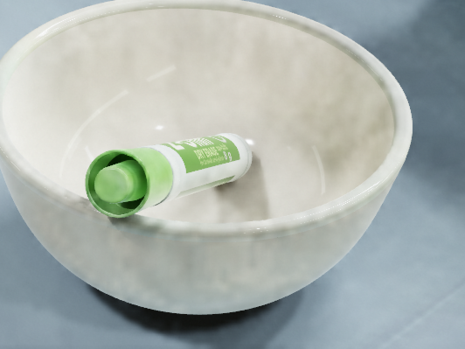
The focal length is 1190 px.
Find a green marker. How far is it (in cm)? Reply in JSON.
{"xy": [202, 160], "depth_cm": 35.7}
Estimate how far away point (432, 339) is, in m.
0.355
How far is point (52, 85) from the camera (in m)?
0.399
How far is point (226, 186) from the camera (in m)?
0.418
